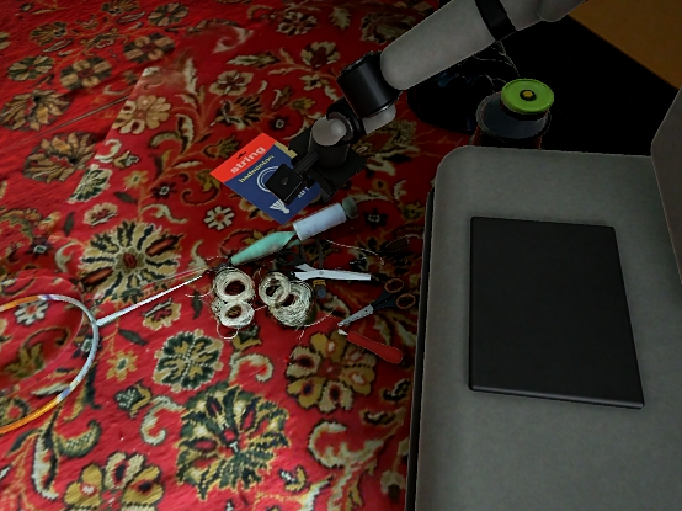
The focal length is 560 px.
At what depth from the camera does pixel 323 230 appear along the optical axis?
0.853 m

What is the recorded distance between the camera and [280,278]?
0.795 meters

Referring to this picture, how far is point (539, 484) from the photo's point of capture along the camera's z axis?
1.477ft

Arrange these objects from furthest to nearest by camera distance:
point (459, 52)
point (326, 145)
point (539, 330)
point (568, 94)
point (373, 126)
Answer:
point (568, 94) → point (326, 145) → point (373, 126) → point (459, 52) → point (539, 330)

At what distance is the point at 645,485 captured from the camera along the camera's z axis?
1.462 ft

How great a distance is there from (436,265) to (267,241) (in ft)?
1.007

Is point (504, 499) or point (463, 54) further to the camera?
point (463, 54)

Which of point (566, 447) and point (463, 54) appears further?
point (463, 54)

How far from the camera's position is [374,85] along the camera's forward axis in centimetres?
64.2

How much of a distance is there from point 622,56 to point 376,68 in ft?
2.232

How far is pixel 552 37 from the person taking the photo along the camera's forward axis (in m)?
1.118

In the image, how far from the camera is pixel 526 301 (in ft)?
1.776

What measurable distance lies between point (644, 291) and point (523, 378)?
0.163 metres

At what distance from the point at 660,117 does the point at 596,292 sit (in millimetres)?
591

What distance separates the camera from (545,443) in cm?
46.9

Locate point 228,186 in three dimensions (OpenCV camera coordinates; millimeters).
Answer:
(-187, -115, 931)

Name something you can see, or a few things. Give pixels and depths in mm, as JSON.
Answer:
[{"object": "black handled scissors", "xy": [299, 261], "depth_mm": 820}, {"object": "small scissors", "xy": [363, 313], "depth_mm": 773}, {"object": "white string coils", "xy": [298, 291], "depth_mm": 801}]

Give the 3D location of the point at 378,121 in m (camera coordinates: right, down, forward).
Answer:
(0.045, -0.163, 0.680)
